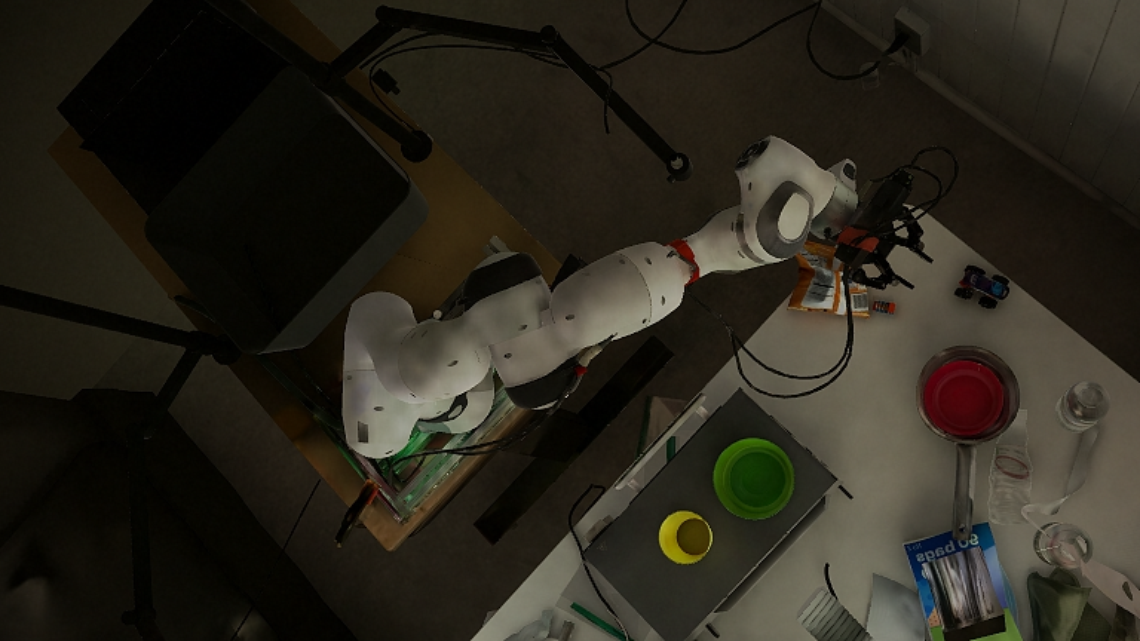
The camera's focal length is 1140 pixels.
Query: What depth does the camera see the toy monster truck located at x=986, y=285 at?
A: 1.8 m
B: 8.7 m
C: 4.0 m
D: 0.8 m
Result: A
Query: Depth of the red bowl located at x=953, y=408 from the viewer?
A: 1.0 m
B: 1.8 m
Result: B
Query: Depth of the green bowl located at x=751, y=484 from the viewer?
A: 1.1 m
B: 1.7 m
Result: B
